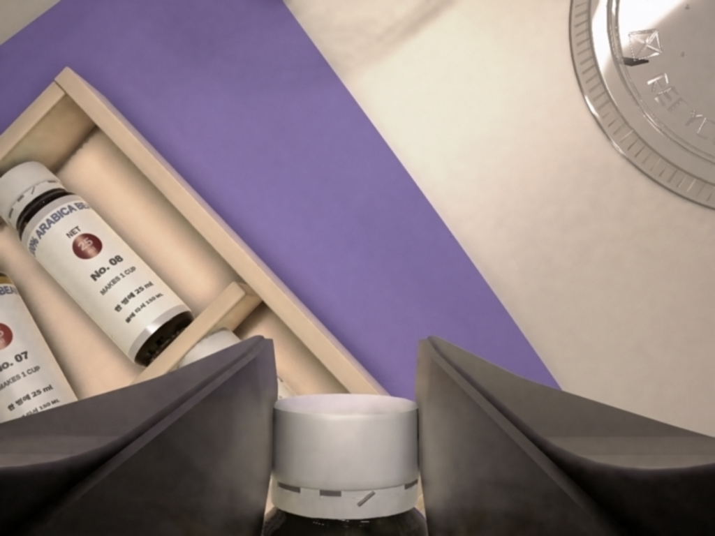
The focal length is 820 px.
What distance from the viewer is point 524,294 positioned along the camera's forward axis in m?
0.261

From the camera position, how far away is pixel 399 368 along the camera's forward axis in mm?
263

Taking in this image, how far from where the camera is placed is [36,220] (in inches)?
10.22

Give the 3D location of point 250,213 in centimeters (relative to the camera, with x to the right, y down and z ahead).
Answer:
(-3.6, -1.8, 27.6)

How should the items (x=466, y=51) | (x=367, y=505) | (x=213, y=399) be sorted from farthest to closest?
(x=466, y=51) → (x=367, y=505) → (x=213, y=399)

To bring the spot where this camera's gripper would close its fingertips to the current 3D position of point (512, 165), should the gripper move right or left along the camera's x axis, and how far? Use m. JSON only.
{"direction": "right", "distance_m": 0.053}

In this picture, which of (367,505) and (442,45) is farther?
(442,45)

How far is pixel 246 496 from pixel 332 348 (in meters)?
0.149

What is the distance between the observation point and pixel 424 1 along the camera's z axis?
0.905ft

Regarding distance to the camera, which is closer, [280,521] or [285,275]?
[280,521]

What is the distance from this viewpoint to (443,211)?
268mm

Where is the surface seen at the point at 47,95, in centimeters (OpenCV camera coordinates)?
(-9.9, -5.5, 26.3)

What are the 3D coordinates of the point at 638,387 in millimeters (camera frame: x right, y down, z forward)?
(86, 37, 252)

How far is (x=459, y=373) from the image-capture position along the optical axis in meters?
0.080

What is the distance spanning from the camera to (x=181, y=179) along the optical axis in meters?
0.269

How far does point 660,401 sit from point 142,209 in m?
0.179

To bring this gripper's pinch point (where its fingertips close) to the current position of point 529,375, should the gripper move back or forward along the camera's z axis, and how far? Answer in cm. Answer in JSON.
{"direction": "forward", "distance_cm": 14.2}

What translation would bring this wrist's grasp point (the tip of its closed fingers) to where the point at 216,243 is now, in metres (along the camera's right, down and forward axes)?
(-0.040, -0.021, 0.133)

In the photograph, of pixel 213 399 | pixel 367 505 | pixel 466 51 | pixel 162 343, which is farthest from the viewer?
pixel 466 51

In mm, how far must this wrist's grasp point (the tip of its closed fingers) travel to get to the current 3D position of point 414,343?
150

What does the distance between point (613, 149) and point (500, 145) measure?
1.40 inches

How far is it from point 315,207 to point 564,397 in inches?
8.35

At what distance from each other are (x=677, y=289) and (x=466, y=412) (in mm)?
204

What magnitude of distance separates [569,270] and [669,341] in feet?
0.122

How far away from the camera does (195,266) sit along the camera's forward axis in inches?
10.80

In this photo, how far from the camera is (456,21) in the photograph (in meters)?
0.273

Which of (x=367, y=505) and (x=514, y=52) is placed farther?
(x=514, y=52)
